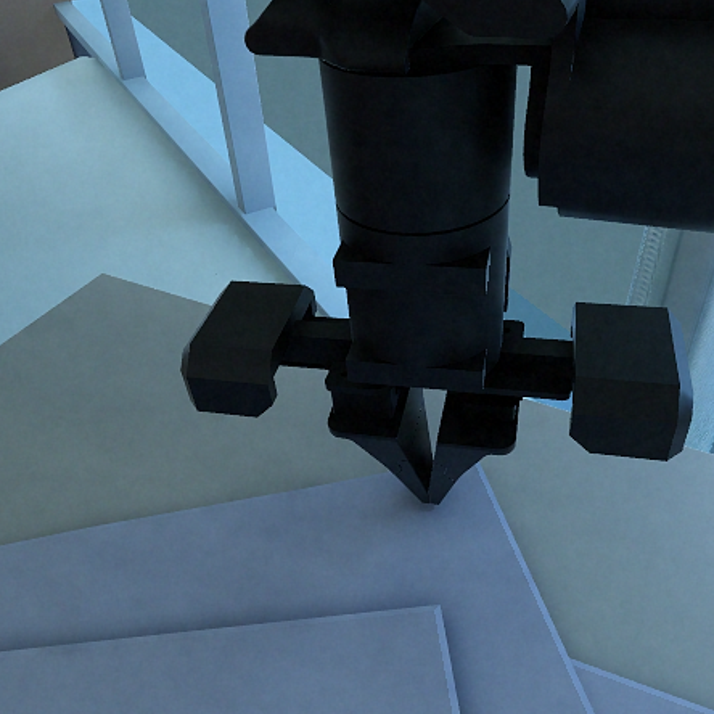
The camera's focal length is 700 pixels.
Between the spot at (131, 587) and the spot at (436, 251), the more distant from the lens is the spot at (131, 587).
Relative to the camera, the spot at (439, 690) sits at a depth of 0.249 m.
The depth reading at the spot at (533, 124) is 0.183 m.
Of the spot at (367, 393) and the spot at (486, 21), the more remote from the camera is the spot at (367, 393).
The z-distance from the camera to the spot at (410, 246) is 0.210 m.
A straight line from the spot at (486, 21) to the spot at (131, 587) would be 0.256 m long.
